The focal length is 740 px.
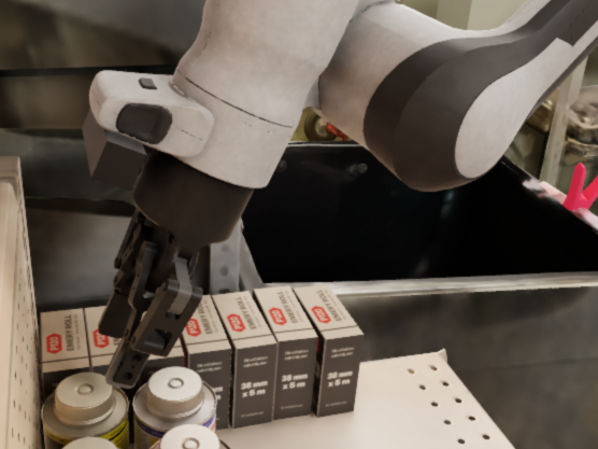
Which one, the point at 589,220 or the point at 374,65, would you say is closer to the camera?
the point at 374,65

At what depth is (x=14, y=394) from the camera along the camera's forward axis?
42.0cm

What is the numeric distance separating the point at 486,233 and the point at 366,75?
882 millimetres

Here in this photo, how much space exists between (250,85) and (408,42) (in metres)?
0.101

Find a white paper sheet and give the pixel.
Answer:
(587,216)

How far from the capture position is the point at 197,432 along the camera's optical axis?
52.6 centimetres

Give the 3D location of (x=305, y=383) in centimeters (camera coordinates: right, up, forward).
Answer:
(0.6, -14.4, 67.8)

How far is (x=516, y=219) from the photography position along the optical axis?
120.2 cm

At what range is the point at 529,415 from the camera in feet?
3.221

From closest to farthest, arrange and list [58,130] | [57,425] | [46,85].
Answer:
[57,425] → [46,85] → [58,130]

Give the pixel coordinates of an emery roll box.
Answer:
(290, 369)

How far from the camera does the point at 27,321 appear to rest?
0.570m

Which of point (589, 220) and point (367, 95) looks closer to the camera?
point (367, 95)

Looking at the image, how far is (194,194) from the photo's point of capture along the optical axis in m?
0.471

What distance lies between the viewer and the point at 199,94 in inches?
17.74

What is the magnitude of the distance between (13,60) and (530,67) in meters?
0.382

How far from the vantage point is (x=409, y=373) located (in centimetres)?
76.6

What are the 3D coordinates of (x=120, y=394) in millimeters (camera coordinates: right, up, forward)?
(-141, -134, 584)

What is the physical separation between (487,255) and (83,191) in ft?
2.329
